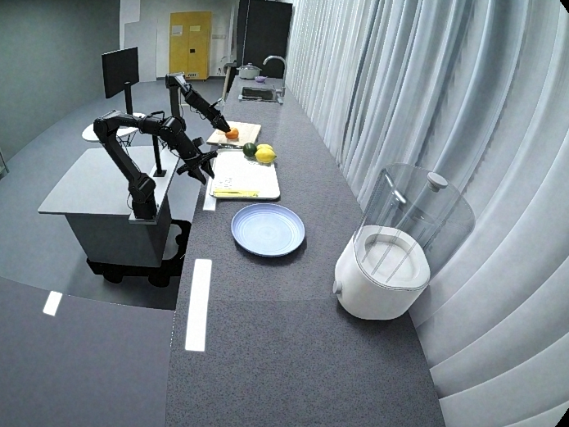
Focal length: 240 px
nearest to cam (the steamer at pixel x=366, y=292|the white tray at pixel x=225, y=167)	steamer
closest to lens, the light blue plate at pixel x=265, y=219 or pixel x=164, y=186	light blue plate at pixel x=265, y=219
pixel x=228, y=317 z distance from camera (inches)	20.5
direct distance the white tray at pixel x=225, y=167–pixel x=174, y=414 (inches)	34.9
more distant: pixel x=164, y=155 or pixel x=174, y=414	pixel x=164, y=155
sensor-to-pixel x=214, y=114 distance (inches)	39.0
